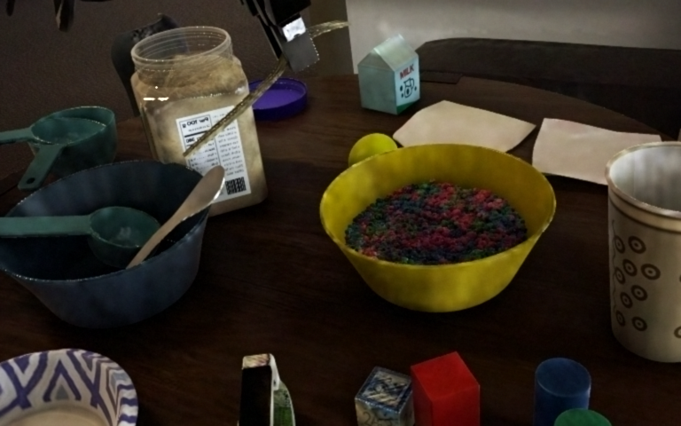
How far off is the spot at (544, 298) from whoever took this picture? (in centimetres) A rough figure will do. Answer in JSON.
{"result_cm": 54}
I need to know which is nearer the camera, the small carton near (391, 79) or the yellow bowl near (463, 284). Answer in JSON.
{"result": "yellow bowl"}
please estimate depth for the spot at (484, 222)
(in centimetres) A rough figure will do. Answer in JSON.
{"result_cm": 57}
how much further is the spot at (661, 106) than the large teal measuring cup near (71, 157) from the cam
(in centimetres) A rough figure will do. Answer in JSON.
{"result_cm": 77}
